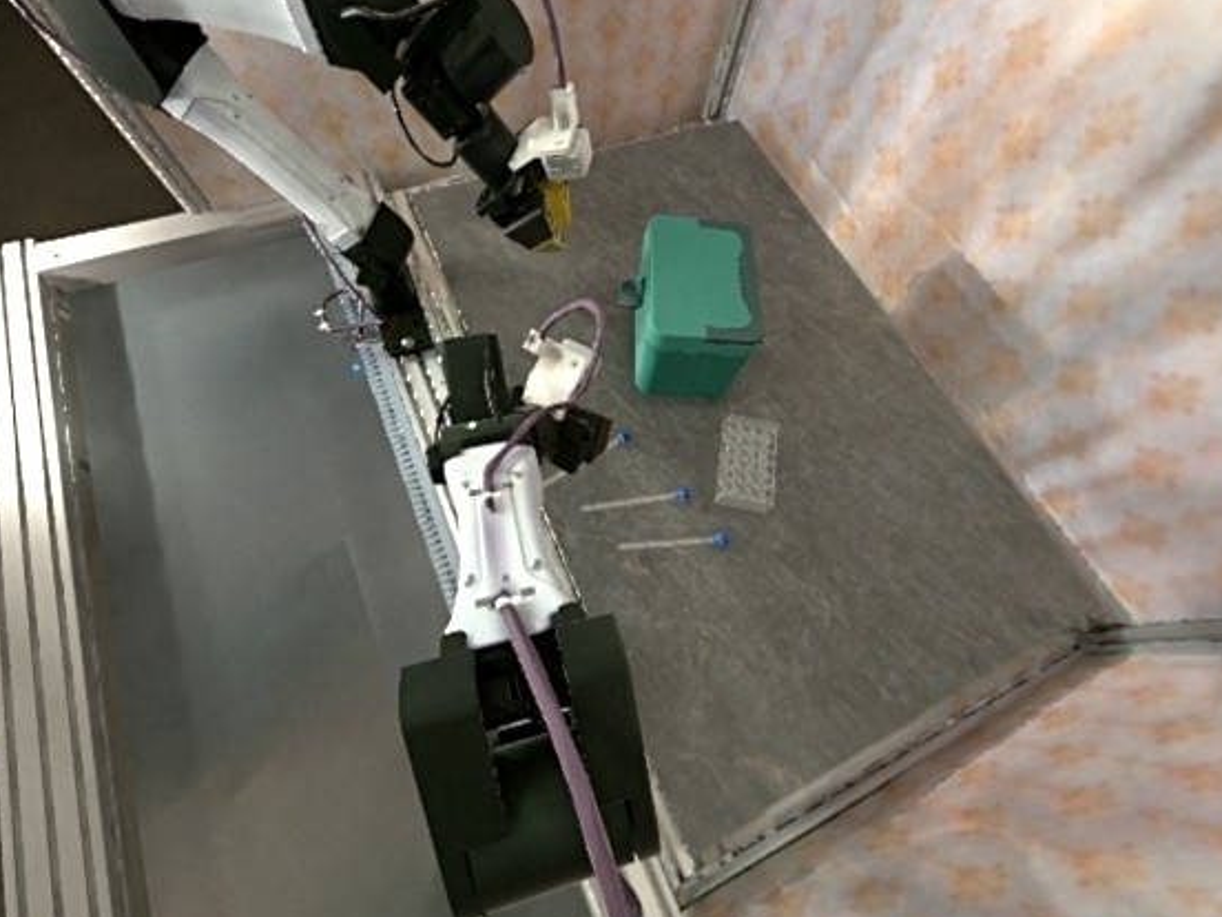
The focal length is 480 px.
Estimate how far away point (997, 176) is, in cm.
64.2
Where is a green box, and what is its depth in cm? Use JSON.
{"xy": [694, 311], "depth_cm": 62.7}
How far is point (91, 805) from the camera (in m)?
0.517
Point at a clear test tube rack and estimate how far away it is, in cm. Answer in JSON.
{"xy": [744, 468], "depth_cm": 71.9}
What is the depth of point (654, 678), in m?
0.610
